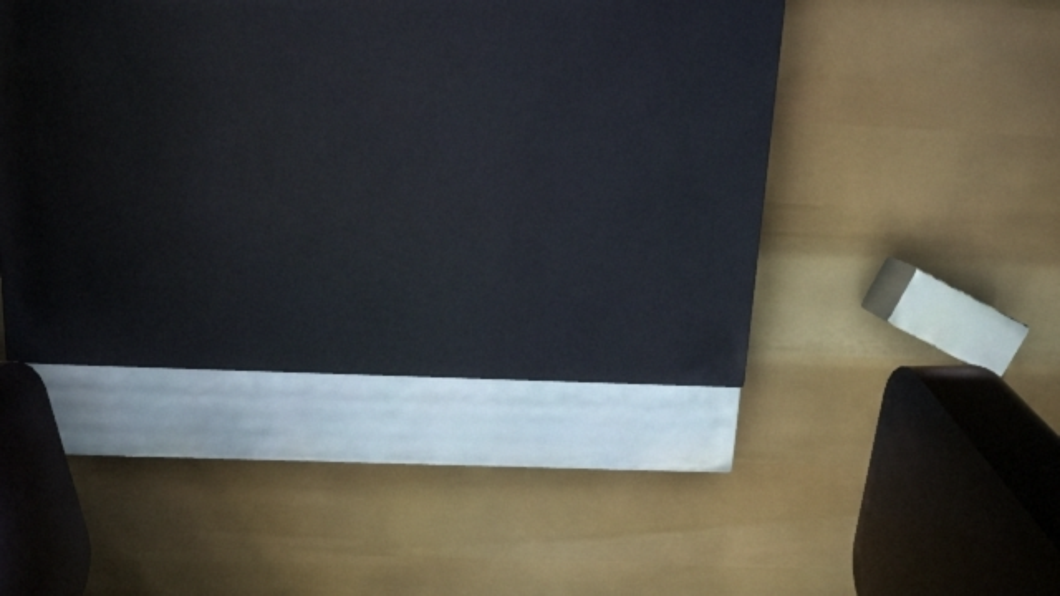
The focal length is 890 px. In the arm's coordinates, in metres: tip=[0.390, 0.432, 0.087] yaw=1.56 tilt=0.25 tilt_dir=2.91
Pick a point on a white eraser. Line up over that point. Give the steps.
White eraser: pixel (925, 315)
Going straight down, the gripper lands at: (474, 243)
Offset right in the image ≈ 0.096 m
Offset up in the image ≈ -0.017 m
Image right, in the arm's axes = (cos(yaw), sin(yaw)) = (cos(1.56), sin(1.56)) = (0.011, 1.000)
Image up, in the arm's axes = (-sin(yaw), cos(yaw)) = (-1.000, 0.011)
Move = offset right · image right + offset up · image up = 0.096 · (0.011, 1.000) + (-0.017) · (-1.000, 0.011) = (0.018, 0.096) m
Target = tip + move = (0.390, 0.432) + (0.018, 0.096) = (0.408, 0.528) m
Length of the move = √(0.018² + 0.096²) = 0.098 m
Lined up already (within 0.02 m)? 0.098 ≥ 0.02, so no
